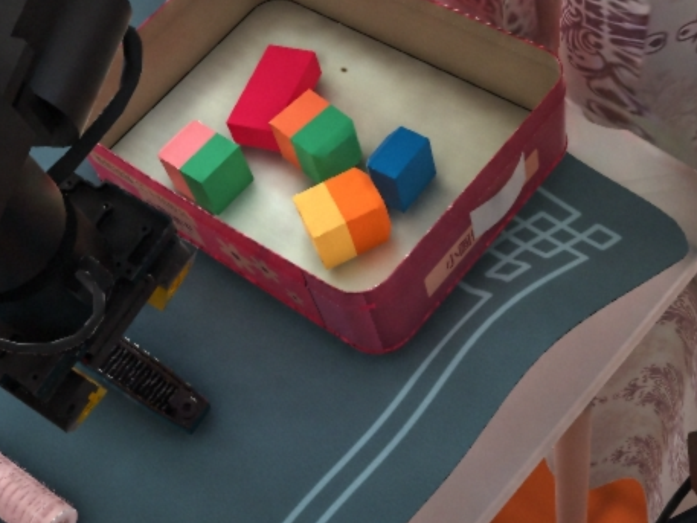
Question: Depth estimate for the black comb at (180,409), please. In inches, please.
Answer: 22.6

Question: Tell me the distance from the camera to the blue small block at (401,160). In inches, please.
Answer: 23.4

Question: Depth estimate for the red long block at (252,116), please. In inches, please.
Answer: 25.4

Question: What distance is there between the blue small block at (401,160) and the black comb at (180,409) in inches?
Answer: 7.1

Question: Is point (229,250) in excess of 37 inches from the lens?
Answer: Nope

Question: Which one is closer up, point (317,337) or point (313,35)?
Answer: point (317,337)

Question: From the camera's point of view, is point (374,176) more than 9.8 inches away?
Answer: Yep

